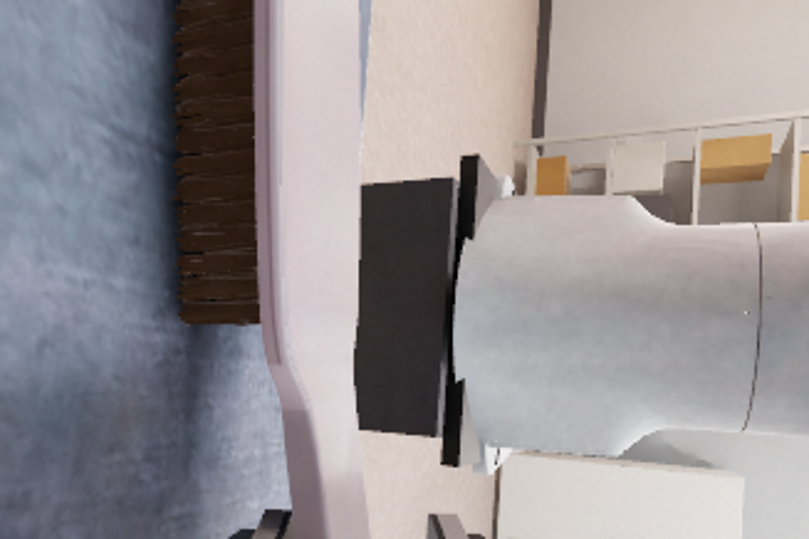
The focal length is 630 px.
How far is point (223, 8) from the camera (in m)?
0.137
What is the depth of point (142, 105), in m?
0.136
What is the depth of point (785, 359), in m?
0.286
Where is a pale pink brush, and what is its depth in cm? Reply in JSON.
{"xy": [258, 161], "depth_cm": 13.0}
